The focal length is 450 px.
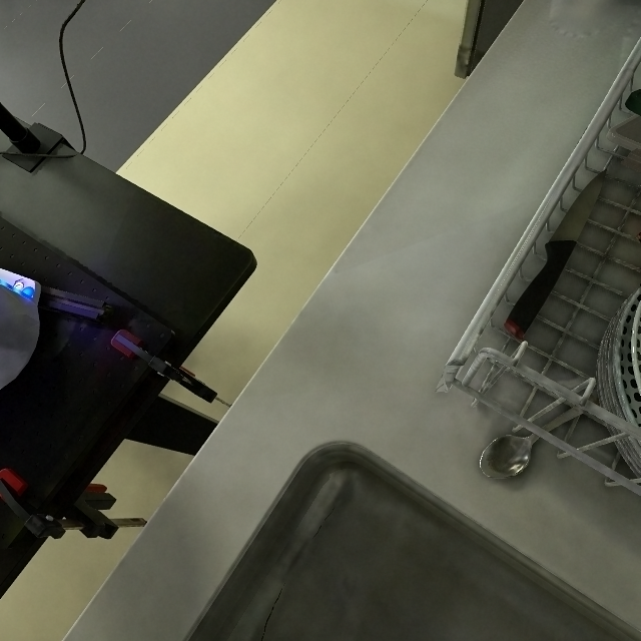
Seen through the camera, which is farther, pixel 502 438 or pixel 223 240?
pixel 223 240

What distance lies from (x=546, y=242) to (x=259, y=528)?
1.462 feet

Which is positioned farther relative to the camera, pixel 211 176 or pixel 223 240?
pixel 211 176

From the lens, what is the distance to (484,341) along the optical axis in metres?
0.493

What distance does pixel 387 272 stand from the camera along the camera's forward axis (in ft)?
1.769

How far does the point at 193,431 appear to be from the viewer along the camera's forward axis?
949 mm

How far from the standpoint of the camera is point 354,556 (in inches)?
21.66

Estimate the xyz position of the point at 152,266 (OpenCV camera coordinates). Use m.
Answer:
(-0.233, -0.075, 0.632)

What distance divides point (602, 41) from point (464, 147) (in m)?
0.263

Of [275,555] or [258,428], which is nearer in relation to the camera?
[258,428]

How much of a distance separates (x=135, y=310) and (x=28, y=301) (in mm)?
122

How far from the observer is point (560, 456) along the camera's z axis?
0.425 metres

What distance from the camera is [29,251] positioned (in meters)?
0.656

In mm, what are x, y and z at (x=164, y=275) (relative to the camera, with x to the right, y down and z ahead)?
(-214, -61, 624)

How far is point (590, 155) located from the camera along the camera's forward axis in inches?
22.19

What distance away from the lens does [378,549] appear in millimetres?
550

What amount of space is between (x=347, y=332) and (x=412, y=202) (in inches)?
7.48
